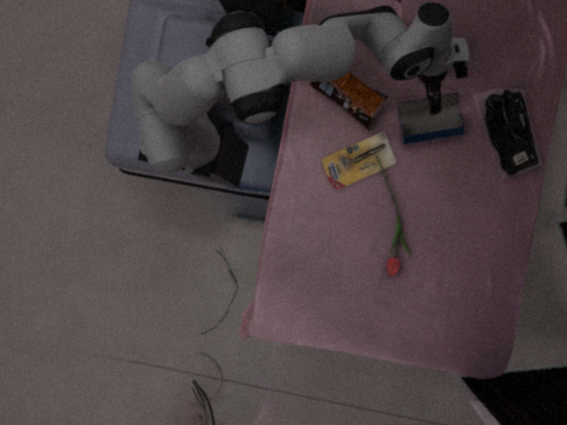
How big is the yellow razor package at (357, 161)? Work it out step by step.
Real size: about 19.0 cm
Endpoints: (327, 175), (390, 147)
Apparent size = sqrt((390 - 327)^2 + (175 - 147)^2) = 69 px
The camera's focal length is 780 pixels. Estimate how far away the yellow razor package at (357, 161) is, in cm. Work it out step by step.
Distance from the camera = focal length * real size / apparent size = 780 * 19.0 / 69 = 214.8 cm
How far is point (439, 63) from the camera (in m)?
1.807
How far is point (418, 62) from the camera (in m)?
1.727
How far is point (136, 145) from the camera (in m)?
2.554
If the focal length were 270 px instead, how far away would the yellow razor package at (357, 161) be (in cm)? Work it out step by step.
Distance from the camera = focal length * real size / apparent size = 270 * 19.0 / 69 = 74.3 cm
